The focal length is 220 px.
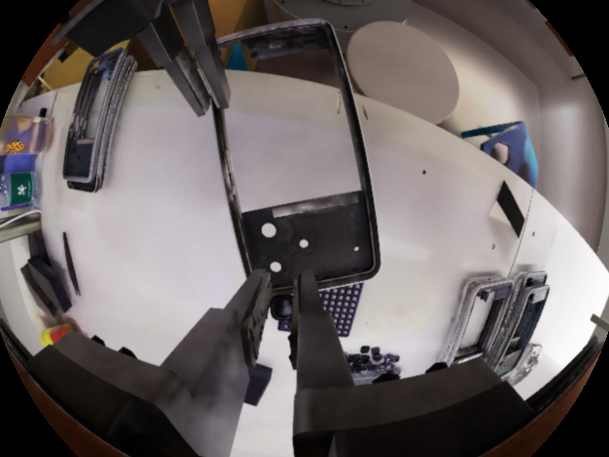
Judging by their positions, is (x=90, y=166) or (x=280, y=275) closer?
(x=280, y=275)

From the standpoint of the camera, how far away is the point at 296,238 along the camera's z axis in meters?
0.13

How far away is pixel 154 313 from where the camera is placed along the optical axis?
226 millimetres

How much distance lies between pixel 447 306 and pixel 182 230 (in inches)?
12.64

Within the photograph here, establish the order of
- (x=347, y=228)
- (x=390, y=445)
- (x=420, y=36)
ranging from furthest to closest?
(x=420, y=36) → (x=347, y=228) → (x=390, y=445)

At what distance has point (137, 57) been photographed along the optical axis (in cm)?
21.3

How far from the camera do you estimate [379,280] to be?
0.708 ft

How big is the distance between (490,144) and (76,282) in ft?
3.49

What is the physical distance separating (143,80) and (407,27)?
67.7cm

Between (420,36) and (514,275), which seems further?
(420,36)

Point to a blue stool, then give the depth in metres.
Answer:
[507, 137], 0.481 metres

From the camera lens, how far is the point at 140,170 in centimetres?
19.3

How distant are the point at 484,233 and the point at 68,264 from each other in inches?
23.83

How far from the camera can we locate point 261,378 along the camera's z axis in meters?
0.22

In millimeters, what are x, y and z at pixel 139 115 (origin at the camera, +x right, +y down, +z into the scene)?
(-189, -130, 180)

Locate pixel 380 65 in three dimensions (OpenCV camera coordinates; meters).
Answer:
(0.195, -0.416, 0.435)

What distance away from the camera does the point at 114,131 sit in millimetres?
177

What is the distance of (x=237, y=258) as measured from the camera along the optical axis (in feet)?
0.69
